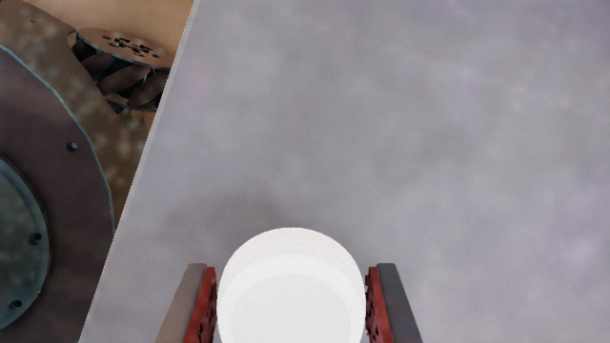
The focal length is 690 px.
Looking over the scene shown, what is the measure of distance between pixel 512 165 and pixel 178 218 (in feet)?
0.38

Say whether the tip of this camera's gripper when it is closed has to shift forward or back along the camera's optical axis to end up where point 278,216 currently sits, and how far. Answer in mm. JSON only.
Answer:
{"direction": "forward", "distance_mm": 49}

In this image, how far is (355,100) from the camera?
0.747ft

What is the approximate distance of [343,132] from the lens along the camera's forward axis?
0.758ft

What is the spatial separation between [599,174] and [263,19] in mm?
125

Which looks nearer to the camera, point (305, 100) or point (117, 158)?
point (305, 100)

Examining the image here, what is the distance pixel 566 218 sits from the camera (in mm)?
241

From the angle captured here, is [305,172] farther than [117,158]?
No

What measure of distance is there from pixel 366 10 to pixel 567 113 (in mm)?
75

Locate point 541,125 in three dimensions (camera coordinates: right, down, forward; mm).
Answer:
(79, -15, 230)

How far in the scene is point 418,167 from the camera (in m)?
0.23

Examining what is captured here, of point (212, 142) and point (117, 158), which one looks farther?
point (117, 158)

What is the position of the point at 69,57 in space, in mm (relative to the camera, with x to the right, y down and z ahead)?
(-275, -133, 807)

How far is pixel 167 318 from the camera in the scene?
6.33 inches

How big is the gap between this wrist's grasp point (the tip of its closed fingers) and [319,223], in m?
0.05

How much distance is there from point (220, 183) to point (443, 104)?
0.08 metres

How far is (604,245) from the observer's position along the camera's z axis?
0.24m

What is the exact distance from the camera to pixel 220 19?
0.22 metres

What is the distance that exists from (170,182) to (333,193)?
0.06 m

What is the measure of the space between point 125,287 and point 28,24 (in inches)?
25.59

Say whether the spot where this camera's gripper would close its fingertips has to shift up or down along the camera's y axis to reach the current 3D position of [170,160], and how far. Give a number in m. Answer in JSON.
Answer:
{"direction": "up", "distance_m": 0.037}

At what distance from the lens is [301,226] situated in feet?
0.79

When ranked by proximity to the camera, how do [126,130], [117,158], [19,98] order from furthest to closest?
[126,130] > [117,158] > [19,98]

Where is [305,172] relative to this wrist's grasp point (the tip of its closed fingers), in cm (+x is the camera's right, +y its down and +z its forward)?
(0.4, -3.3, 4.4)

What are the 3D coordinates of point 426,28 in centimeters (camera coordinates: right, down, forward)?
(3.9, -4.6, 22.1)

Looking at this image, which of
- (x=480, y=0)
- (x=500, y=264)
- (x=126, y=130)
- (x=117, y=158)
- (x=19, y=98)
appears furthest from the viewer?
(x=126, y=130)

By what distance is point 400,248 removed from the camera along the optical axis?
24.4 centimetres
